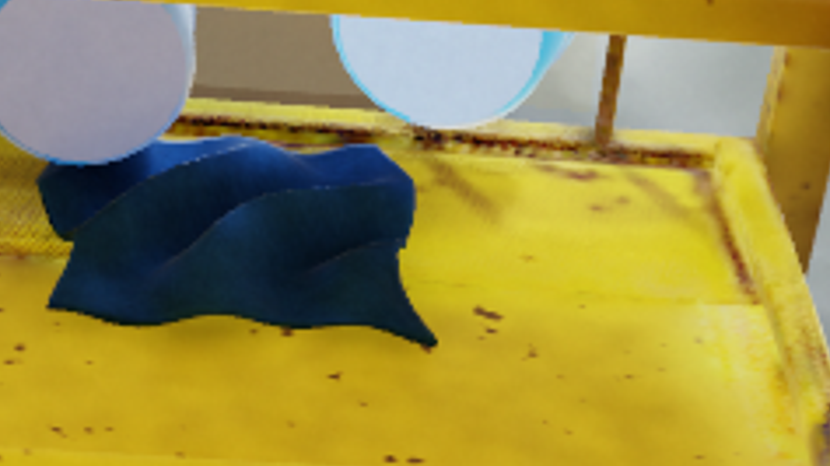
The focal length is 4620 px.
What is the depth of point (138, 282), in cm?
111.5
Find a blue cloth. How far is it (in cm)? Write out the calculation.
Position in the image: (278, 215)
Opposite edges: (52, 225), (405, 245)
Apparent span = √((405 − 52)² + (245 − 225)²) = 354 px
True span ≈ 8.7 cm
Depth = focal length × true span ÷ apparent span = 4620 × 8.7 ÷ 354 = 113.5 cm
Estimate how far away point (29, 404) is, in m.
1.069
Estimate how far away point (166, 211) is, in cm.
113.3
